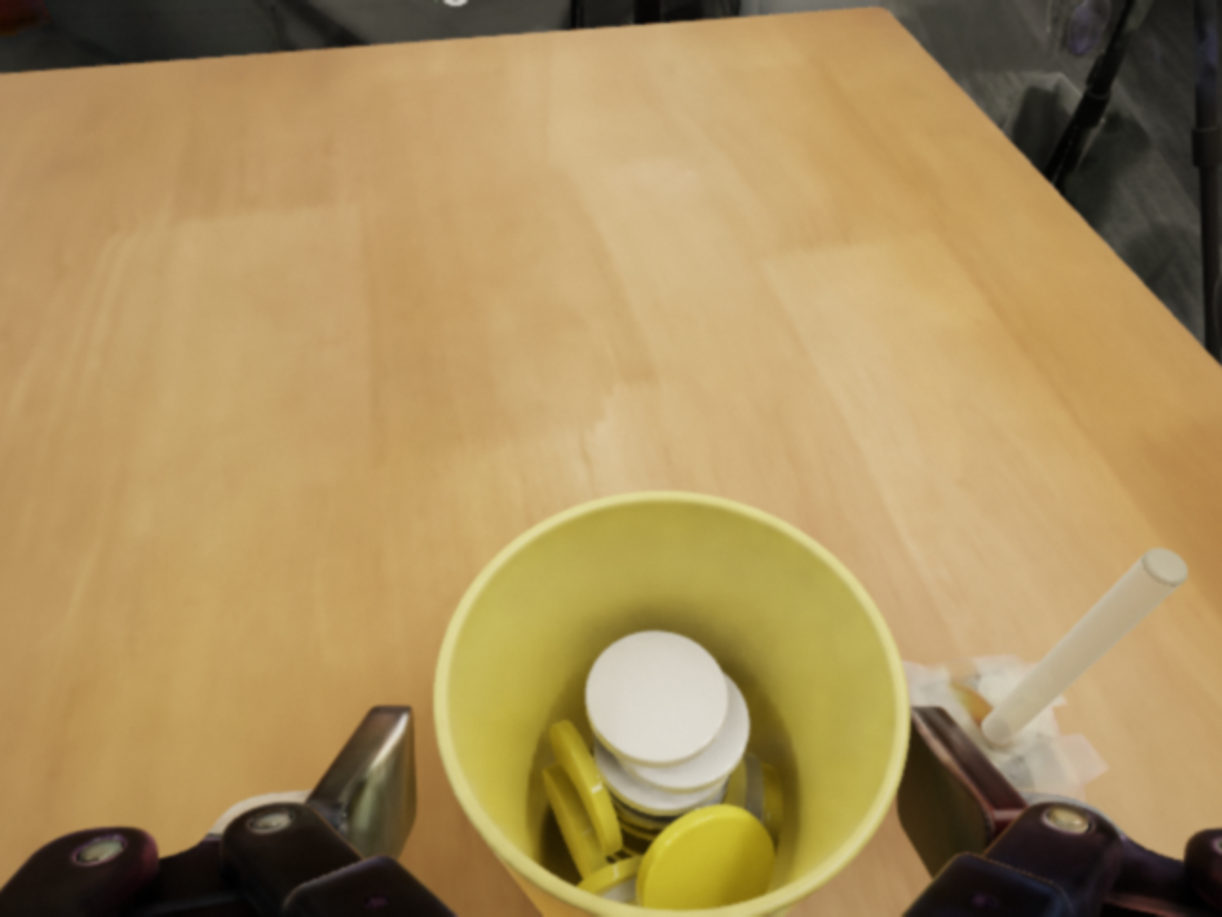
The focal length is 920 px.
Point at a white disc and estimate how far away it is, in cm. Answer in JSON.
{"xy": [682, 715], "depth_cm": 18.0}
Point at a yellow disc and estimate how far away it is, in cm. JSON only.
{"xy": [590, 788], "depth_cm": 18.0}
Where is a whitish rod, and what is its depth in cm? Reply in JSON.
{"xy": [1106, 627], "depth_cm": 17.5}
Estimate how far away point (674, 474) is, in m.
0.289
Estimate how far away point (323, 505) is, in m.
0.279
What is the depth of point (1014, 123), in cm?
167.6
